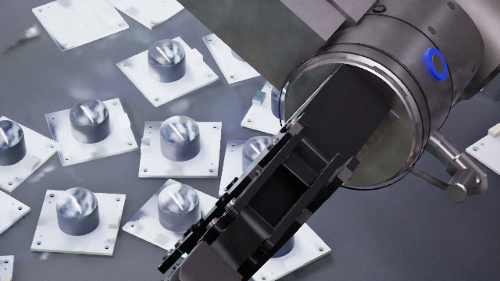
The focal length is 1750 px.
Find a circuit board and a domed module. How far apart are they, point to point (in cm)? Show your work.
Circuit board: at (87, 212), depth ≈ 86.9 cm
Domed module: at (182, 151), depth ≈ 91.0 cm
Offset in the image plane ≈ 5.5 cm
Depth offset = 91.0 − 86.9 = 4.1 cm
Total distance = √(offset in the image plane² + depth offset²) = √(5.5² + 4.1²) = 6.9 cm
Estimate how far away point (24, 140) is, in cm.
92.0
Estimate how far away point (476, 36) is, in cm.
72.2
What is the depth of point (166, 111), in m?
0.949
